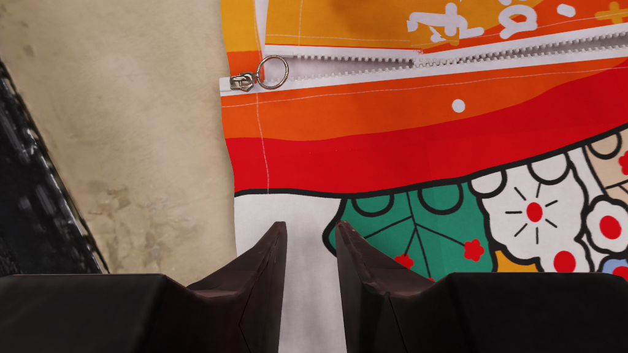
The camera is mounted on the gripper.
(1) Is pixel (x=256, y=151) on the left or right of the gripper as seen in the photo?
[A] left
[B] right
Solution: A
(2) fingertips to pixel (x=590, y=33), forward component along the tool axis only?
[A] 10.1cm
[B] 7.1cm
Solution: A
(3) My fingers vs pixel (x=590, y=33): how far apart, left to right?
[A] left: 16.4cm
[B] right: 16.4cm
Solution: B
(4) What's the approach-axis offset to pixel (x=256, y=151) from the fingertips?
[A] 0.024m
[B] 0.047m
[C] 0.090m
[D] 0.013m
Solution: B
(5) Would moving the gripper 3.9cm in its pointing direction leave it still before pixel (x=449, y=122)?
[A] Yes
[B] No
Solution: A
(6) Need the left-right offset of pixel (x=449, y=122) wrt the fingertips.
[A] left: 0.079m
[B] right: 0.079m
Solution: B
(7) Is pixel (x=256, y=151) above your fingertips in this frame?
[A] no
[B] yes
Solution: B
